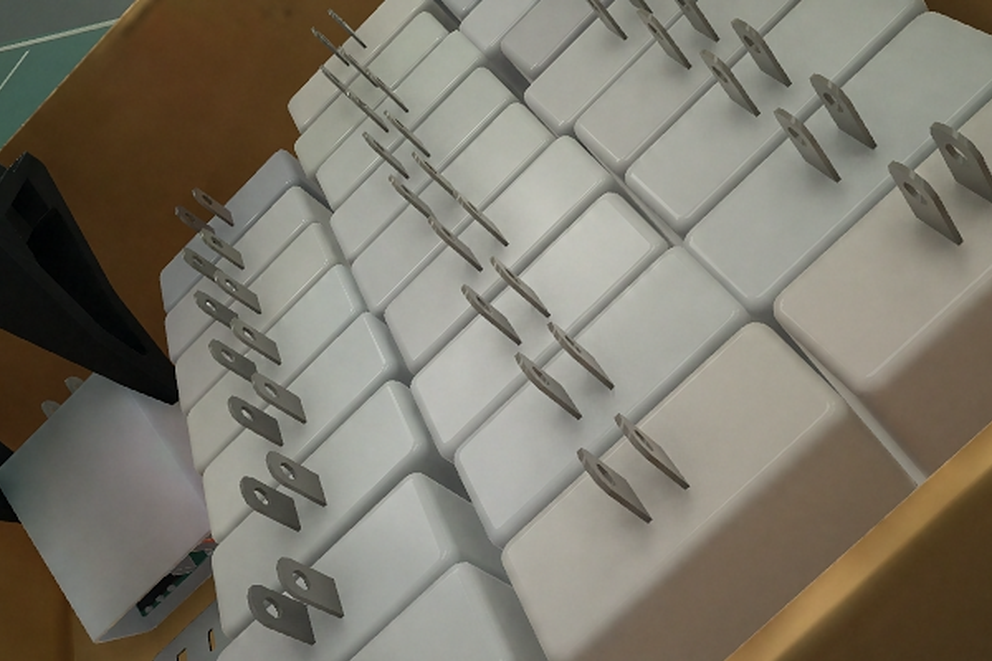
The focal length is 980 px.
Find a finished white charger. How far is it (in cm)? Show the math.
Location: (503, 332)
Endpoints: (419, 413), (628, 205)
Span in pixels = √((628 - 419)² + (413 - 205)²) = 295 px
Real span ≈ 5.1 cm
Depth = focal length · real span / span in pixels = 980 · 5.1 / 295 = 16.9 cm
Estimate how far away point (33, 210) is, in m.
0.275
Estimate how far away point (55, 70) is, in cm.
81.6
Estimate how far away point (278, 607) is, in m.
0.158
